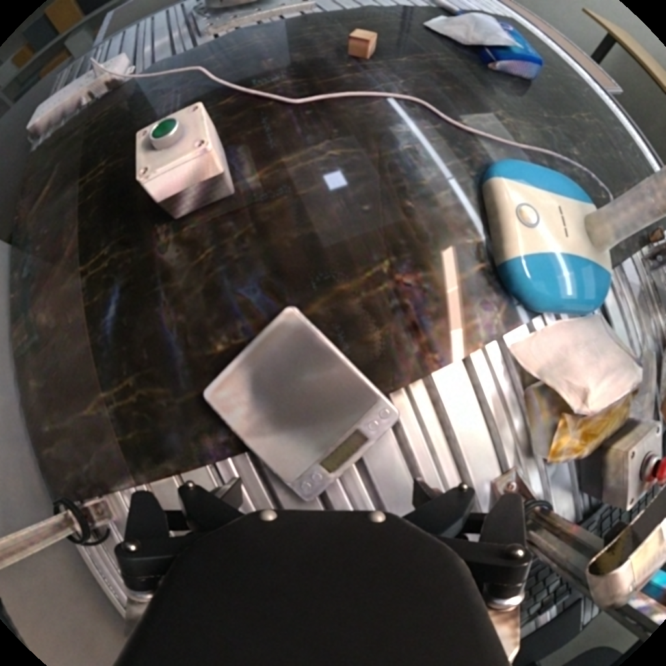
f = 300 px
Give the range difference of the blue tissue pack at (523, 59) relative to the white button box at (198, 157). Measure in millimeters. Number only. 66
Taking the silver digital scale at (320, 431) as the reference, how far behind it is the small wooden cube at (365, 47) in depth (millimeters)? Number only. 56
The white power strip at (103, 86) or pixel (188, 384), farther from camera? white power strip at (103, 86)
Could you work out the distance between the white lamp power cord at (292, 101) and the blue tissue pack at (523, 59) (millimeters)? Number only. 375
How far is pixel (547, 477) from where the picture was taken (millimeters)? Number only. 228
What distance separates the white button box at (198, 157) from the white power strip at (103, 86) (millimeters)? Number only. 409
